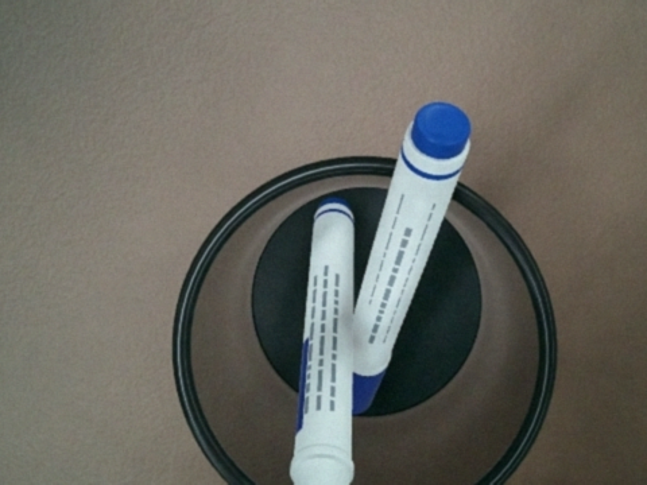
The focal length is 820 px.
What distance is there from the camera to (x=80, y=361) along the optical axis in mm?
293

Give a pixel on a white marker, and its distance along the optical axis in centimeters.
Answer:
(328, 282), 23.9 centimeters

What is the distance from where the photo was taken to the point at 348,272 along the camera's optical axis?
0.247 meters

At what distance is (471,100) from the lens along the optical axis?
282mm

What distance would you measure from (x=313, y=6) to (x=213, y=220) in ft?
0.270

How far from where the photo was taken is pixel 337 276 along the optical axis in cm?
24.2

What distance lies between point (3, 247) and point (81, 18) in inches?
3.35

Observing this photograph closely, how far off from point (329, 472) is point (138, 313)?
0.126m

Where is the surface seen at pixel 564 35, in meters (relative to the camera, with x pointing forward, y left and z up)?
(0.280, -0.083, 0.072)

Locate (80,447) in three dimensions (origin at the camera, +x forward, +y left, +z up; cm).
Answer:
(29.4, 8.6, -7.3)

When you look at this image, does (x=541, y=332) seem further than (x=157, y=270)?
No

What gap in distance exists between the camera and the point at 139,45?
28.8 centimetres

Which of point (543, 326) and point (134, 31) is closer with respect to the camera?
point (543, 326)

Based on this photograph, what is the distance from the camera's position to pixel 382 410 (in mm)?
285

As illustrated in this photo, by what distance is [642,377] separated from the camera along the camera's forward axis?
28.2 centimetres

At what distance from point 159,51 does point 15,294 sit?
100mm

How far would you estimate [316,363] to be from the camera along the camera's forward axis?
21.4 centimetres

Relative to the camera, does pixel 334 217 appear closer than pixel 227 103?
Yes
